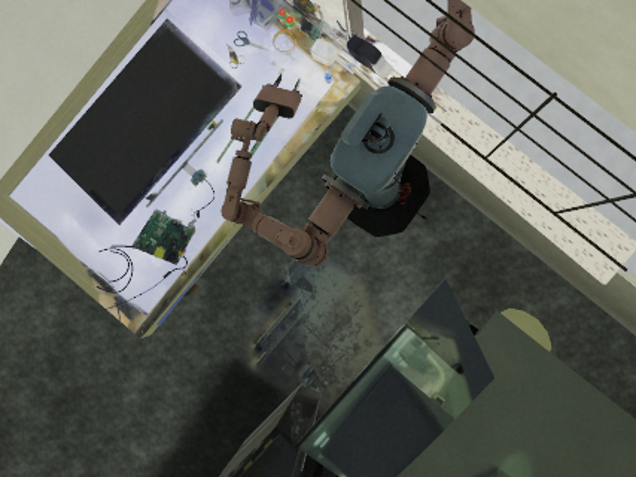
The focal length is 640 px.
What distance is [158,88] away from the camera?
2.460 metres

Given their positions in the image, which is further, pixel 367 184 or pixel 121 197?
pixel 121 197

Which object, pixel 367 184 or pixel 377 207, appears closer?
pixel 367 184

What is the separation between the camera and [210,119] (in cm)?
243.6

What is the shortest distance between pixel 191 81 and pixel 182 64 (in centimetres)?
7.4

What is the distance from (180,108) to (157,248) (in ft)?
1.785

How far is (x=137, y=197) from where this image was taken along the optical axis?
2459mm

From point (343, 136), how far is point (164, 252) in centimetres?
101.6

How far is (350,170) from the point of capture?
185.6cm

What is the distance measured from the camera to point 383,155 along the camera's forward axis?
184.9 centimetres

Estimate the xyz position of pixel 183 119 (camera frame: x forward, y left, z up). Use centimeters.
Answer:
(244.7, 51.3, 45.4)

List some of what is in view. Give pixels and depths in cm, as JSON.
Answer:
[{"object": "translucent plastic tub", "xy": [323, 49], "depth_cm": 231.7}, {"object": "black lcd panel", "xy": [172, 115], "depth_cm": 245.2}, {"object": "green circuit board", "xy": [157, 239], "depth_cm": 243.8}]

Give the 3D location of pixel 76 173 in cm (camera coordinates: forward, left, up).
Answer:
(248.7, 94.4, 25.4)

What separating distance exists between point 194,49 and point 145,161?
46.8 centimetres

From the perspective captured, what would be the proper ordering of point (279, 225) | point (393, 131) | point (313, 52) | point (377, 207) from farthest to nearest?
point (377, 207), point (313, 52), point (279, 225), point (393, 131)

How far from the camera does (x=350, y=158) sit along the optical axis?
73.14 inches

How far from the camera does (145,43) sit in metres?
2.469

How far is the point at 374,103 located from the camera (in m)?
1.694
